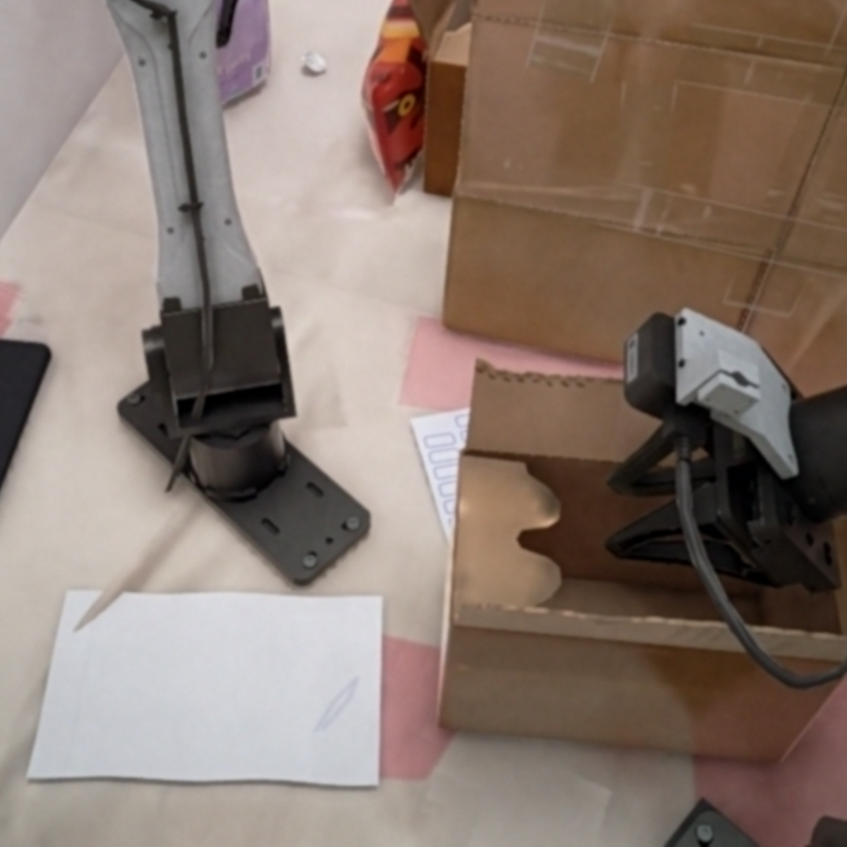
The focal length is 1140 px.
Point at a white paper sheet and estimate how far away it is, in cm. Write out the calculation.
Pixel: (145, 650)
Opposite edges: (48, 683), (379, 690)
Size in pixels = √((379 - 48)² + (690 - 683)²) = 331 px
Physical size ≈ 20.1 cm
Distance = focal length × physical size / size in pixels = 1140 × 20.1 / 331 = 69.2 cm
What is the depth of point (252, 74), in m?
1.04
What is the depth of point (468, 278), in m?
0.83
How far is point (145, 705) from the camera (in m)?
0.68
